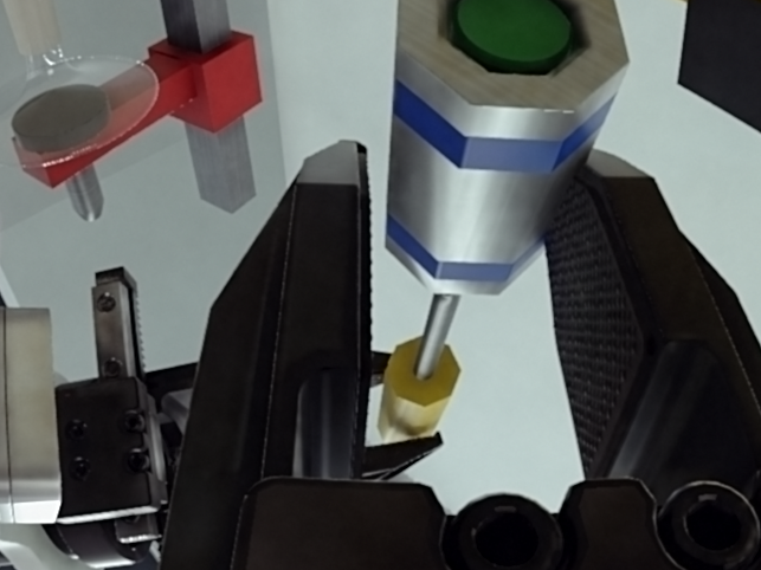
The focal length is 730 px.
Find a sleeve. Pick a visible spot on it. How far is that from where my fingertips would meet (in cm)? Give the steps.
Where the fingertips would meet: pixel (470, 151), depth ≈ 10.5 cm
Sleeve: pixel (455, 116), depth ≈ 7.0 cm
Forward = object depth − fingertip depth = 7.0 − 10.5 = -3.5 cm
Right of the fingertips ≈ -0.8 cm
Down from the fingertips ≈ -0.1 cm
Distance = √(forward² + right² + down²) = √((-3.5)² + (-0.8)² + (-0.1)²) = 3.6 cm
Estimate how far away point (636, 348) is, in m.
0.061
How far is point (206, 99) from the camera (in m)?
0.264
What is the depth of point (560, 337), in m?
0.090
